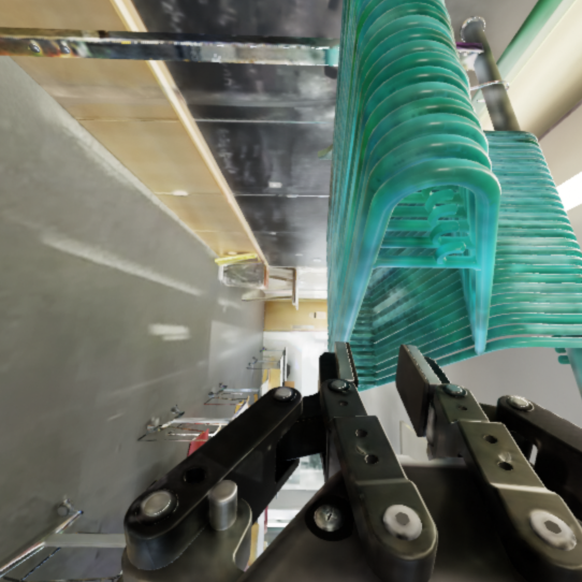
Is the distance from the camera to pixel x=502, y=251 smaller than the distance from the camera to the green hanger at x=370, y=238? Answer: No
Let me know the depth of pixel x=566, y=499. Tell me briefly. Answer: It's roughly 3.6 in from the lens.
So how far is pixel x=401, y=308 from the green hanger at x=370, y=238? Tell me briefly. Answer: Somewhere around 11.1 in.
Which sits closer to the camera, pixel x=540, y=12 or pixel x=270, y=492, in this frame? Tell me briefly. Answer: pixel x=270, y=492
